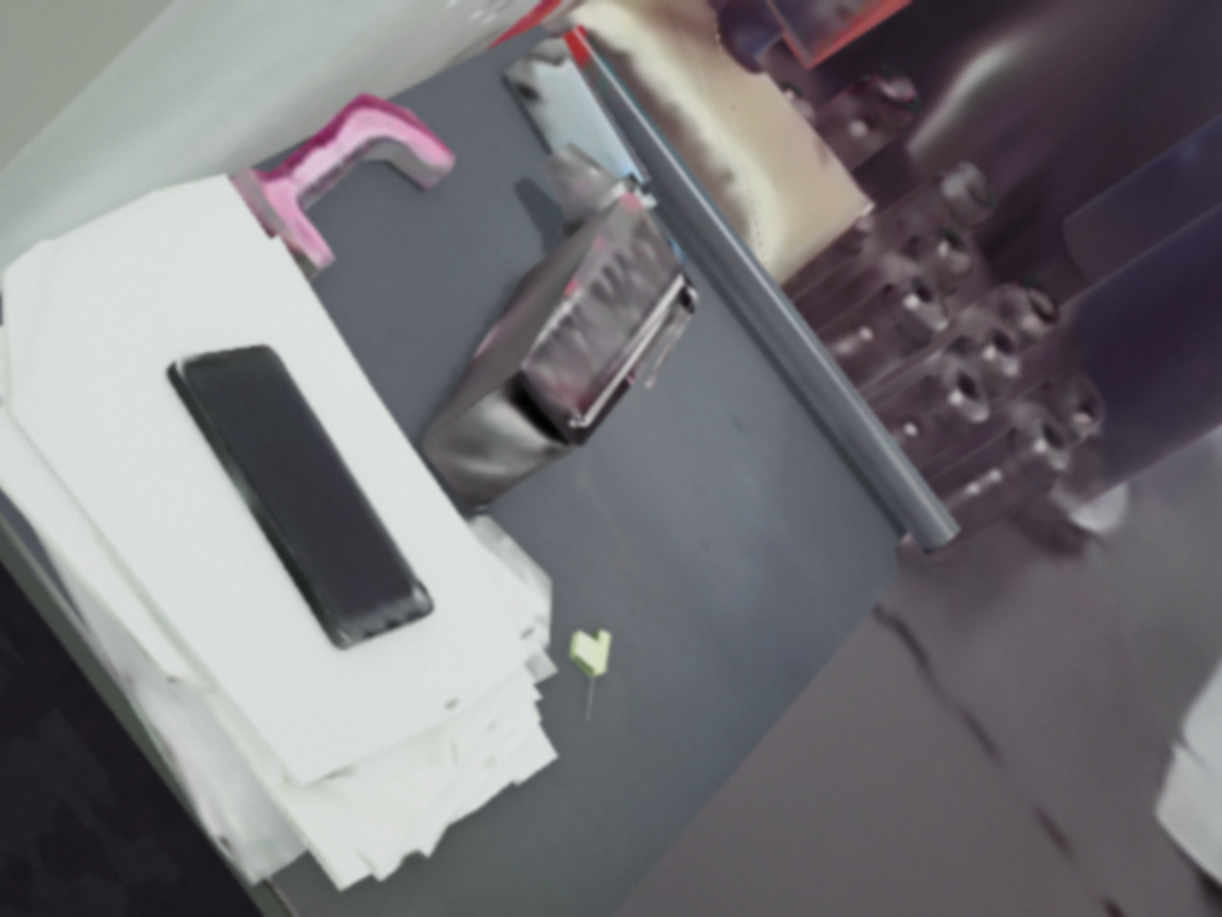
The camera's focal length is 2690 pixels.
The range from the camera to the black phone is 1.4 meters.
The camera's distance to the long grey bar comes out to 1.9 meters.
